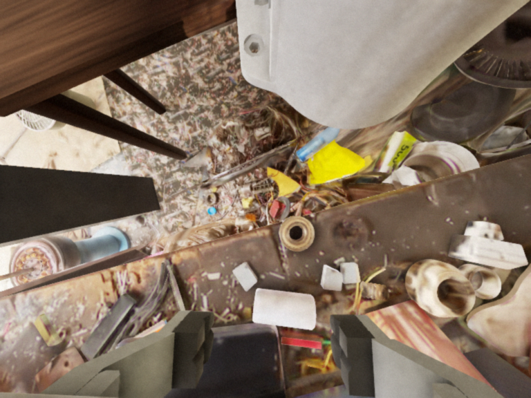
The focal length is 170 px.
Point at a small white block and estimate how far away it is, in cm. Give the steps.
Location: (328, 276)
Edges: (321, 279), (359, 274)
Apparent span = √((359 − 321)² + (279 − 274)²) = 38 px
Actual span ≈ 3.8 cm
Depth = focal length × actual span / apparent span = 170 × 3.8 / 38 = 17.0 cm
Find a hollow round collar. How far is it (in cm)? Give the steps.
Location: (446, 289)
Edges: (423, 308), (457, 268)
Apparent span = √((457 − 423)² + (308 − 268)²) = 52 px
Actual span ≈ 4.9 cm
Depth = focal length × actual span / apparent span = 170 × 4.9 / 52 = 16.0 cm
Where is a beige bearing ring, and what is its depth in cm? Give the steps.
Location: (305, 226)
Edges: (296, 215), (296, 251)
Apparent span = 251 − 215 = 36 px
Actual span ≈ 3.6 cm
Depth = focal length × actual span / apparent span = 170 × 3.6 / 36 = 17.0 cm
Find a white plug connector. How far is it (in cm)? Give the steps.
Location: (480, 250)
Edges: (486, 265), (495, 224)
Apparent span = √((495 − 486)² + (265 − 224)²) = 42 px
Actual span ≈ 4.1 cm
Depth = focal length × actual span / apparent span = 170 × 4.1 / 42 = 16.6 cm
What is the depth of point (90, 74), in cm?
24.0
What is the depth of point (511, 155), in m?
0.390
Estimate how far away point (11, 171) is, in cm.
32.0
